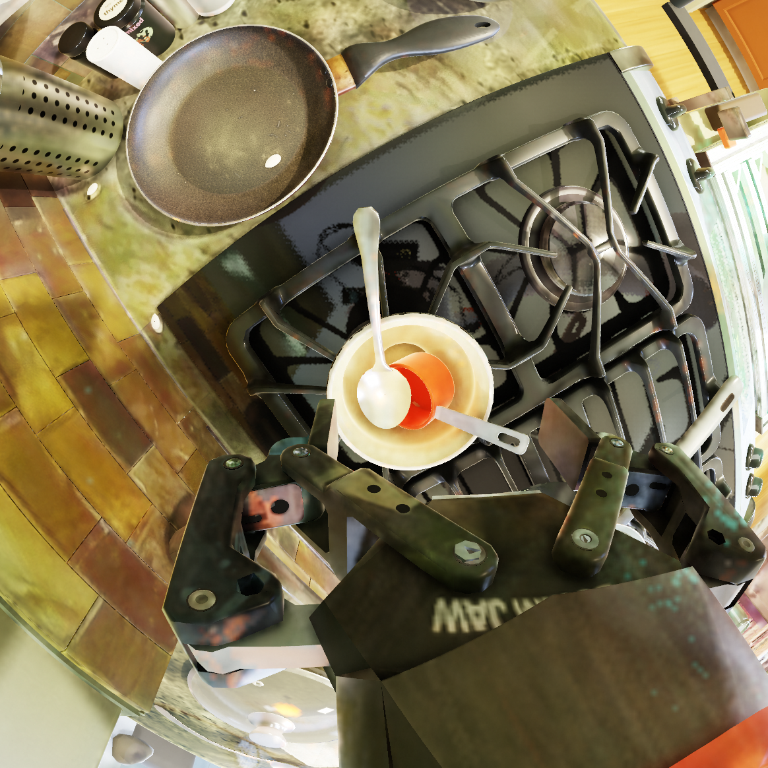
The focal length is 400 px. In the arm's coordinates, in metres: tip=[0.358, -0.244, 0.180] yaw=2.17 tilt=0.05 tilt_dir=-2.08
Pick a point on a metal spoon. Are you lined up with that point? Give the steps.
Metal spoon: pixel (377, 386)
Spot straight below the gripper: (409, 336)
Offset right in the image ~ -0.025 m
Offset up in the image ~ -0.033 m
Image right, in the arm's axes = (cos(yaw), sin(yaw)) = (cos(2.17), sin(2.17)) = (-0.564, 0.826)
Image up, in the arm's axes = (-sin(yaw), cos(yaw)) = (-0.826, -0.564)
Move = offset right * image right + offset up * image up = -0.025 * (-0.564, 0.826) + (-0.033) * (-0.826, -0.564) = (0.041, -0.002) m
Goal = tip + move = (0.358, -0.244) + (0.041, -0.002) = (0.399, -0.246) m
Distance to move = sqrt(0.041**2 + (-0.002)**2) = 0.041 m
Lined up (within 0.02 m)? 0.041 >= 0.02, so no
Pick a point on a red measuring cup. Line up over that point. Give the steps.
Red measuring cup: pixel (433, 385)
Spot straight below the gripper: (409, 336)
Offset right in the image ~ 0.014 m
Offset up in the image ~ -0.027 m
Image right, in the arm's axes = (cos(yaw), sin(yaw)) = (cos(2.17), sin(2.17)) = (-0.564, 0.826)
Image up, in the arm's axes = (-sin(yaw), cos(yaw)) = (-0.826, -0.564)
Move = offset right * image right + offset up * image up = 0.014 * (-0.564, 0.826) + (-0.027) * (-0.826, -0.564) = (0.014, 0.027) m
Goal = tip + move = (0.358, -0.244) + (0.014, 0.027) = (0.372, -0.217) m
Distance to move = sqrt(0.014**2 + 0.027**2) = 0.030 m
Lined up already (within 0.02 m)? 0.030 >= 0.02, so no
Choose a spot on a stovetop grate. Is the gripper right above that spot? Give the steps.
Stovetop grate: pixel (434, 210)
Spot straight below the gripper: (409, 336)
Offset right in the image ~ 0.025 m
Offset up in the image ~ 0.102 m
Image right, in the arm's axes = (cos(yaw), sin(yaw)) = (cos(2.17), sin(2.17)) = (-0.564, 0.826)
Image up, in the arm's axes = (-sin(yaw), cos(yaw)) = (-0.826, -0.564)
Move = offset right * image right + offset up * image up = 0.025 * (-0.564, 0.826) + 0.102 * (-0.826, -0.564) = (-0.098, -0.037) m
Goal = tip + move = (0.358, -0.244) + (-0.098, -0.037) = (0.260, -0.281) m
Distance to move = sqrt((-0.098)**2 + (-0.037)**2) = 0.105 m
Lined up (within 0.02 m)? 0.105 >= 0.02, so no
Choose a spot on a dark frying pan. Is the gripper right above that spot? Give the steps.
Dark frying pan: pixel (226, 139)
Spot straight below the gripper: (409, 336)
Offset right in the image ~ -0.164 m
Offset up in the image ~ 0.184 m
Image right, in the arm's axes = (cos(yaw), sin(yaw)) = (cos(2.17), sin(2.17)) = (-0.564, 0.826)
Image up, in the arm's axes = (-sin(yaw), cos(yaw)) = (-0.826, -0.564)
Move = offset right * image right + offset up * image up = -0.164 * (-0.564, 0.826) + 0.184 * (-0.826, -0.564) = (-0.059, -0.239) m
Goal = tip + move = (0.358, -0.244) + (-0.059, -0.239) = (0.299, -0.483) m
Distance to move = sqrt((-0.059)**2 + (-0.239)**2) = 0.246 m
Lined up (within 0.02 m)? 0.246 >= 0.02, so no
